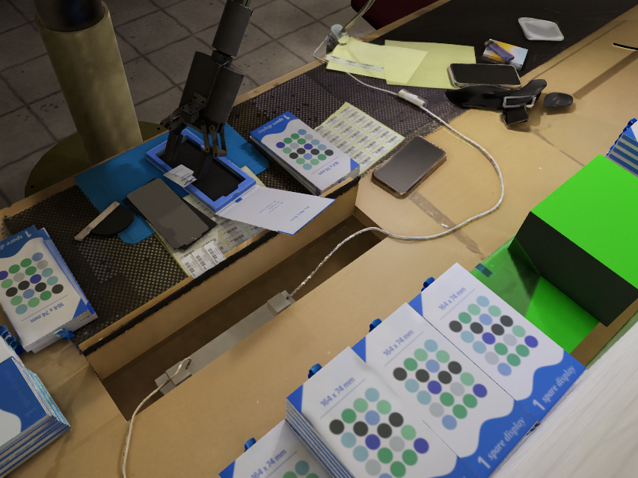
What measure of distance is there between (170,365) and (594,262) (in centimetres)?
69.3

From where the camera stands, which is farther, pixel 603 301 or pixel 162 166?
pixel 162 166

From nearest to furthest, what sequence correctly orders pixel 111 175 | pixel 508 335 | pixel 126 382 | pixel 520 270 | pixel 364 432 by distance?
pixel 364 432, pixel 508 335, pixel 520 270, pixel 126 382, pixel 111 175

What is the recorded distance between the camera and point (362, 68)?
127.7cm

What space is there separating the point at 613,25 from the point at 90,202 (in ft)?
4.590

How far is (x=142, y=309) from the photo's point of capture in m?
0.801

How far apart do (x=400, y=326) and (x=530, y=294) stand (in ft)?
0.796

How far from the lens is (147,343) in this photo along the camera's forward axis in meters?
0.840

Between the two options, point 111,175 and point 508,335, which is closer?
point 508,335

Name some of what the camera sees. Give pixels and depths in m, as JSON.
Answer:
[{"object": "black strap", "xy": [469, 96], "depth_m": 1.225}, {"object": "green black box", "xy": [600, 214], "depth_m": 0.796}, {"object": "open packaging box", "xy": [284, 212], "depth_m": 0.900}, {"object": "white alcohol swab packet", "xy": [179, 178], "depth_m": 1.013}, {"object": "smartphone", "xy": [389, 175], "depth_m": 1.068}, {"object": "yellow label sheet", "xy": [378, 66], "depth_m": 1.285}]

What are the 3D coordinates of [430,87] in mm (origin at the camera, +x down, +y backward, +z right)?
(-353, -1258, 258)

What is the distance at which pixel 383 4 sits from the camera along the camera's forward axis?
2.124m

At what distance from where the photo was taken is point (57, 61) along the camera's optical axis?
1.197m

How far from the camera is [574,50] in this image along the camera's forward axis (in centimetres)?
138.9

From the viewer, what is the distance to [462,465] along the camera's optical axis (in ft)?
1.990

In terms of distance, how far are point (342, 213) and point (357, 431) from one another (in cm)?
47.7

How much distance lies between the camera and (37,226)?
0.952 metres

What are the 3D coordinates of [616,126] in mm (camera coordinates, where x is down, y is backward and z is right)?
(-250, -1219, 661)
